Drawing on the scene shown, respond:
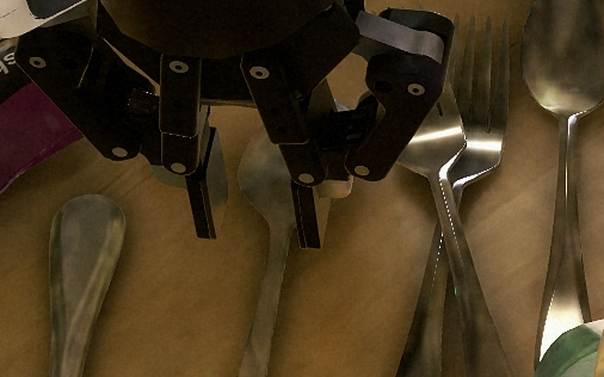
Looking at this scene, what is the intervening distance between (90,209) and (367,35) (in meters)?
0.169

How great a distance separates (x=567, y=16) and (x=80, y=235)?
190 millimetres

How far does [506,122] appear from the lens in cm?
101.3

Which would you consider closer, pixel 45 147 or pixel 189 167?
pixel 189 167

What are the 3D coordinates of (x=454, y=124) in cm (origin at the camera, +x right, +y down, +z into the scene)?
(5.3, -2.2, 100.8)

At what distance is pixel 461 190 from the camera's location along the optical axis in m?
0.989

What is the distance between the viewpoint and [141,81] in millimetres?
932

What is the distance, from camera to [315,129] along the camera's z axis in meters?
0.907

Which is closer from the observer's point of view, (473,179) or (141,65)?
(141,65)

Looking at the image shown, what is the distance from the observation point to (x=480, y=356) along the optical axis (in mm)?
947

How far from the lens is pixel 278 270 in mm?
977

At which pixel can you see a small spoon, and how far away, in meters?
(574, 59), 1.027 meters

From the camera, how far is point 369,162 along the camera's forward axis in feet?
2.974

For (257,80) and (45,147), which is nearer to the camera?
(257,80)

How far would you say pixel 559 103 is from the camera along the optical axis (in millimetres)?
1018

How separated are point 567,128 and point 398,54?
14.3 cm

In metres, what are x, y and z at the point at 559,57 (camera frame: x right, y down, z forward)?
(0.091, -0.046, 1.028)

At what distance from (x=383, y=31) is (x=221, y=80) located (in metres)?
0.054
